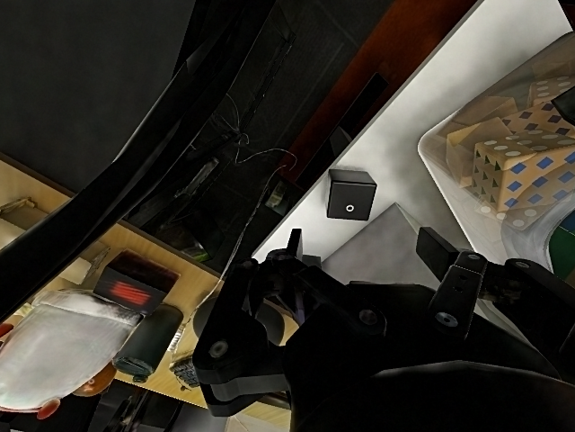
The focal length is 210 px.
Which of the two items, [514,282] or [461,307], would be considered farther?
[514,282]

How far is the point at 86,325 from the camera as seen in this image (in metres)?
0.448

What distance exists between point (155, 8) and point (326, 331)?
15.05 inches

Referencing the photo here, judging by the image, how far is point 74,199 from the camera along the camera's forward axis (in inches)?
1.61

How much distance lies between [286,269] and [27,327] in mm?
552

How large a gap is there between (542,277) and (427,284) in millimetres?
207

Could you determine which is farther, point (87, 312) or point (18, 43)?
point (87, 312)

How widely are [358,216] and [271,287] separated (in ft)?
0.934

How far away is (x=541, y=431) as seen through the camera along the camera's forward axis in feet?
0.084

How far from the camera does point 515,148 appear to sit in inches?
6.77

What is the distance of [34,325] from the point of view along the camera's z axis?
15.69 inches

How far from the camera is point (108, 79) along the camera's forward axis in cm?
31.0

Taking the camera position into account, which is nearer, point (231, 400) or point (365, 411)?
point (365, 411)

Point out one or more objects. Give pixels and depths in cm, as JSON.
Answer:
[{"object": "wooden puzzle cube", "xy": [514, 150], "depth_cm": 17.0}, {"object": "dark green cylinder", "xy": [139, 355], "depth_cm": 44.3}, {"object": "tan wooden block", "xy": [462, 133], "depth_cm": 24.8}]

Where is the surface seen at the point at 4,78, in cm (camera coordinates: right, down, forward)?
(-39.5, -19.5, 33.0)

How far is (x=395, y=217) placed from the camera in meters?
0.385

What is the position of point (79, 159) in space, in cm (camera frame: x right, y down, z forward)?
(-34.8, -9.6, 38.5)

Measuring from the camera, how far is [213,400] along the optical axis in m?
0.072
